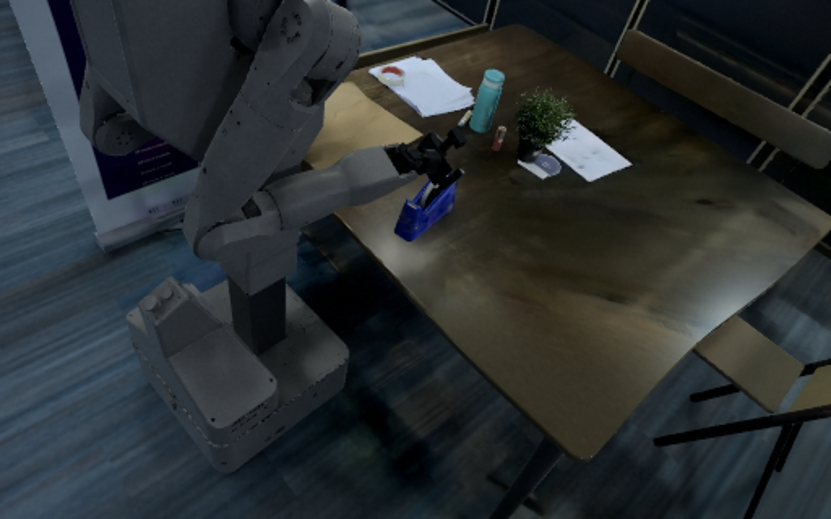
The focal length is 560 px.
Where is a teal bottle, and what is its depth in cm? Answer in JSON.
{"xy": [494, 91], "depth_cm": 173.8}
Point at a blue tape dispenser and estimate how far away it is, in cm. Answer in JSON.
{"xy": [404, 227], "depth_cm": 145.3}
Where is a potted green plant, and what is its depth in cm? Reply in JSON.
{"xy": [536, 127], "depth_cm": 164.6}
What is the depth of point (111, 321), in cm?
199.1
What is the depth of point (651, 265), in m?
1.572
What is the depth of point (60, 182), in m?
2.378
